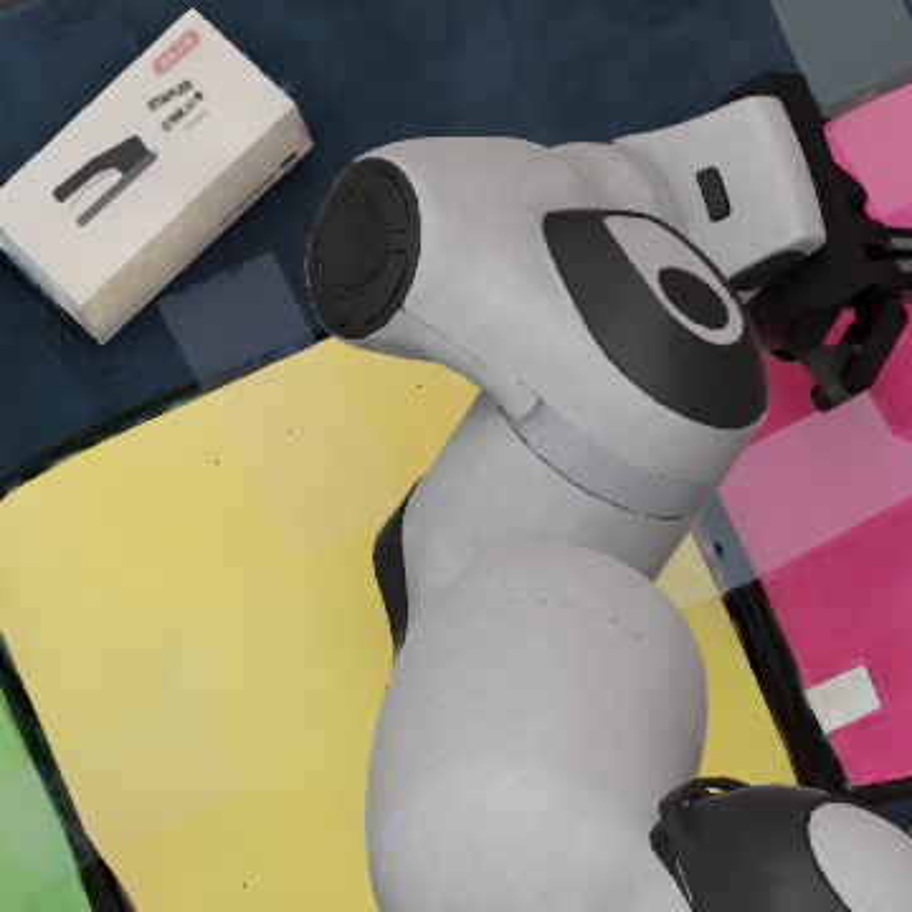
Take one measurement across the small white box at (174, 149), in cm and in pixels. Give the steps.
Real size ≈ 13.0 cm
Edges: (36, 280), (258, 71)
Size in the image = √((258 − 36)² + (280 − 71)²) = 305 px
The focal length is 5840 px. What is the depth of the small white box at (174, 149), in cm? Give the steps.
Distance from the camera = focal length × real size / size in the image = 5840 × 13.0 / 305 = 248.9 cm
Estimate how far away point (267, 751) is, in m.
2.468
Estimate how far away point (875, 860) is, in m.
1.830
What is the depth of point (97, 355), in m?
2.516
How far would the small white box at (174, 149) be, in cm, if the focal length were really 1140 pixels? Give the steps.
Distance from the camera = focal length × real size / size in the image = 1140 × 13.0 / 305 = 48.6 cm
